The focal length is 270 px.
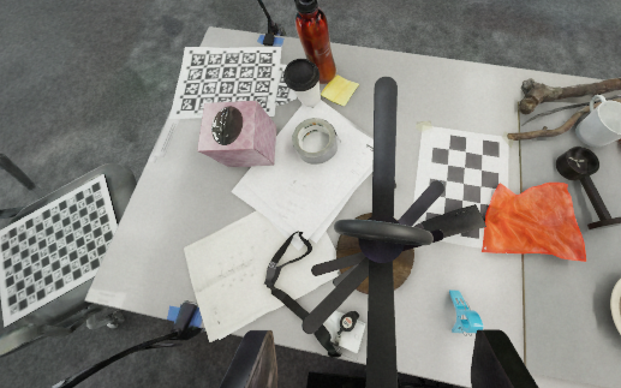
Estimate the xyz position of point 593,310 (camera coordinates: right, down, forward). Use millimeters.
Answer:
(580, 238, 466)

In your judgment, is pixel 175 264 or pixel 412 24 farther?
pixel 412 24

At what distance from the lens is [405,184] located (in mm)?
608

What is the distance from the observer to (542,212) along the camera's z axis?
50.6 cm

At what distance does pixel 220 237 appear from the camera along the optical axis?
683 millimetres

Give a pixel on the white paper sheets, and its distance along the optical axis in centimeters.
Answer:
[312,189], 65.0 centimeters

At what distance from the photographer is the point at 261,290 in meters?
0.638

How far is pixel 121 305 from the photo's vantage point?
704 mm

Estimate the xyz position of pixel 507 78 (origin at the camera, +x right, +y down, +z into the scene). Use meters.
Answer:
(0.533, -0.311, 0.594)

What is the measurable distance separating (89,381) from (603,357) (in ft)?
6.093

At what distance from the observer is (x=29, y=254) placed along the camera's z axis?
3.581 feet

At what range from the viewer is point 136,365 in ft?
4.791

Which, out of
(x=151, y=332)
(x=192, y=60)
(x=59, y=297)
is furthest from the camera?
(x=151, y=332)

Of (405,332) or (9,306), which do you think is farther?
(9,306)

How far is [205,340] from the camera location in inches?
55.52

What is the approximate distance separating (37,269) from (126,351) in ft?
2.356

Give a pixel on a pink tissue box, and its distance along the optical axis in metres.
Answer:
(222,130), 0.586 metres

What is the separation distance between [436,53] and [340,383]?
1750mm

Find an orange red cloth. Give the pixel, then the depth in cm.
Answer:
(536, 218), 50.5 cm

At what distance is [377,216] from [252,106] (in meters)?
0.533
